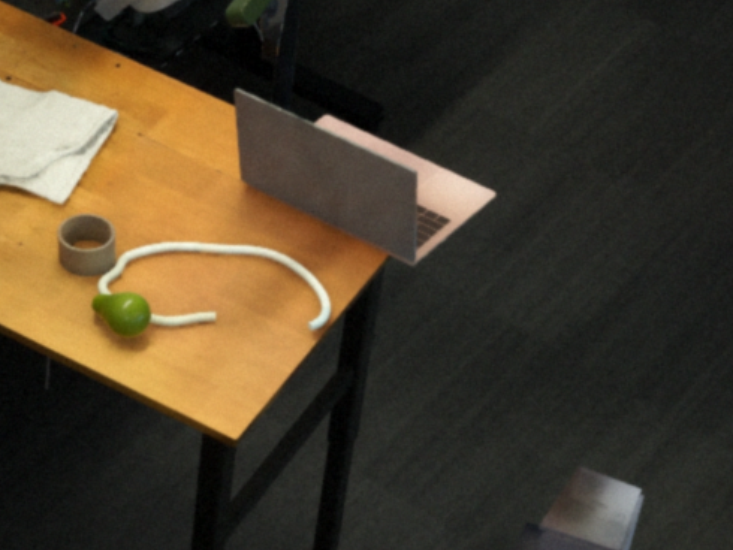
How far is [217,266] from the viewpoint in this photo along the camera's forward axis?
12.371ft

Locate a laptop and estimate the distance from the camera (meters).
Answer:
(349, 196), 3.765 meters

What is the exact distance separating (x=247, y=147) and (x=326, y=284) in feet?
0.79

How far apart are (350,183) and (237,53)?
1646mm

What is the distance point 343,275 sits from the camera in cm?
378.4

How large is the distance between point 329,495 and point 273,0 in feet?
3.54

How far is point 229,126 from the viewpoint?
13.106 feet

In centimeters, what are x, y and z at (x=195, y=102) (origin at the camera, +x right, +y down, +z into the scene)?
(-26.7, -27.0, 402.7)

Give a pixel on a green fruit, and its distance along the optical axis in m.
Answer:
[117,308], 3.605 m

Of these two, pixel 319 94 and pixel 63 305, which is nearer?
pixel 63 305

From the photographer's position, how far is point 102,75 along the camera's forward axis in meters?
4.05

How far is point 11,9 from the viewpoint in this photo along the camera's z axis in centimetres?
414.3

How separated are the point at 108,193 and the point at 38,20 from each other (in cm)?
41.9

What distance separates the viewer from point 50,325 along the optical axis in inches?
143.79

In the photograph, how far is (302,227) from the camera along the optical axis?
12.625ft

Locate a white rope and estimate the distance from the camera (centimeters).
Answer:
(135, 253), 375.6 centimeters

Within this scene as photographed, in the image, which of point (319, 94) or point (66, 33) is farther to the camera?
point (319, 94)

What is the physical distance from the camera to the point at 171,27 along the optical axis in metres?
4.30

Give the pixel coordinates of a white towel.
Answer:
(59,154)

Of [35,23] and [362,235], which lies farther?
[35,23]

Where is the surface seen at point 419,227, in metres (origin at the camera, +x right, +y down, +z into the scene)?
(0.079, -0.070, 3.856)
